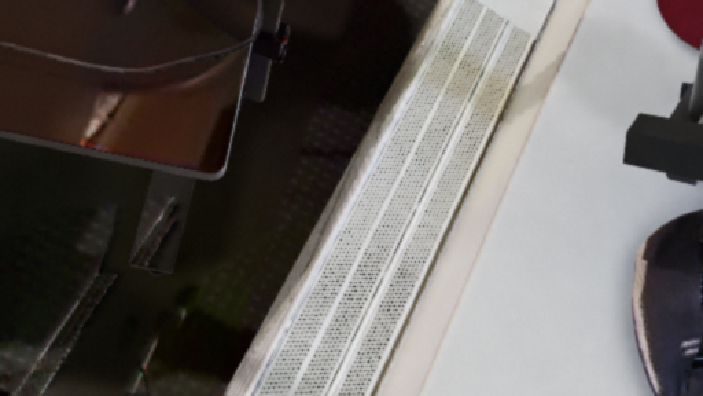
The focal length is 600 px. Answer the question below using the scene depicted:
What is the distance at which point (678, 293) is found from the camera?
0.494m

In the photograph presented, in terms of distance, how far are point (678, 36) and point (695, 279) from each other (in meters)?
0.276

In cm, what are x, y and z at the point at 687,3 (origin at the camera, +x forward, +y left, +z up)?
(61.6, -34.3, 19.8)

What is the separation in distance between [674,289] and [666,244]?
0.131 ft

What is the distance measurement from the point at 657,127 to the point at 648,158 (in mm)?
21

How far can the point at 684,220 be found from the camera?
0.523m

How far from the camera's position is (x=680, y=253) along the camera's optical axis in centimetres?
49.8

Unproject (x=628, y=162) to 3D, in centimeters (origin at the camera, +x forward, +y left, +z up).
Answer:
(40.1, -18.4, 2.3)

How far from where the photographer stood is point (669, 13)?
0.626m

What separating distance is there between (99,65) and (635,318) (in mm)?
490

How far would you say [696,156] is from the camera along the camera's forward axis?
370 millimetres

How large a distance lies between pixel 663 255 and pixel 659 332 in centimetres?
6.4

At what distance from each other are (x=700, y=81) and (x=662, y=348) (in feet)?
0.712

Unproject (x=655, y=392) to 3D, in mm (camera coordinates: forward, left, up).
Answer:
(499, -252, -161)

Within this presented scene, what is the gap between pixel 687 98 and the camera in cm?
46.3

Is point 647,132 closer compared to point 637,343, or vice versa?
point 647,132

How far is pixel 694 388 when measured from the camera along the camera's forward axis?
19.71 inches

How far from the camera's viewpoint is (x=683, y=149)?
37.2 cm

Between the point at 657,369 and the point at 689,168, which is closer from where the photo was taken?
the point at 689,168

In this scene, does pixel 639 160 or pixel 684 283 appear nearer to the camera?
pixel 639 160

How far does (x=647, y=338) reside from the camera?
1.633 feet
